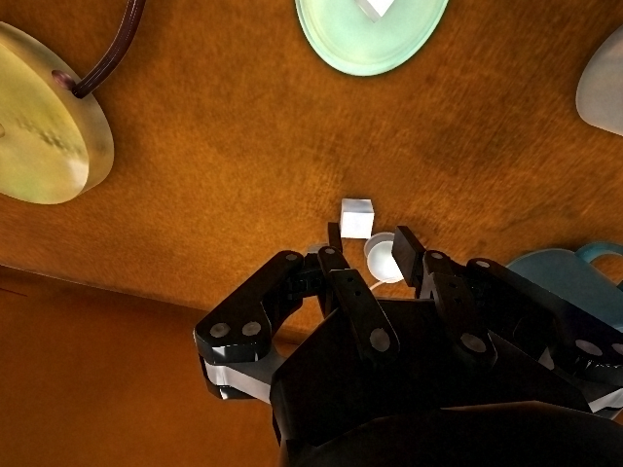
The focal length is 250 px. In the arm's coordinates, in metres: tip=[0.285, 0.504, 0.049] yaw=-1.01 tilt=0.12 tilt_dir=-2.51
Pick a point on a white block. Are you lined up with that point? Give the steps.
White block: at (357, 220)
Going straight down, the gripper lands at: (357, 204)
Error right in the image: about -0.001 m
Error up in the image: about -0.008 m
Image right, in the arm's axes = (cos(yaw), sin(yaw)) = (cos(-1.01), sin(-1.01)) = (0.532, -0.847)
Image up, in the arm's axes = (-sin(yaw), cos(yaw)) = (0.847, 0.532)
Move = error right * image right + error up * image up = -0.001 * (0.532, -0.847) + (-0.008) * (0.847, 0.532) = (-0.007, -0.003) m
New position = tip + move = (0.285, 0.504) + (-0.007, -0.003) = (0.278, 0.501) m
Length of the move = sqrt((-0.007)^2 + (-0.003)^2) = 0.008 m
Lined up (within 0.02 m)? 0.008 < 0.02, so yes
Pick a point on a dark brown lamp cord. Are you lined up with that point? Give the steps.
Dark brown lamp cord: at (131, 22)
Going straight down, the gripper lands at: (357, 204)
Error right in the image: about -0.140 m
Error up in the image: about 0.112 m
Image right, in the arm's axes = (cos(yaw), sin(yaw)) = (cos(-1.01), sin(-1.01)) = (0.532, -0.847)
Image up, in the arm's axes = (-sin(yaw), cos(yaw)) = (0.847, 0.532)
Move = error right * image right + error up * image up = -0.140 * (0.532, -0.847) + 0.112 * (0.847, 0.532) = (0.020, 0.178) m
New position = tip + move = (0.285, 0.504) + (0.020, 0.178) = (0.305, 0.682) m
Length of the move = sqrt(0.020^2 + 0.178^2) = 0.179 m
Lined up (within 0.02 m)? 0.179 >= 0.02, so no
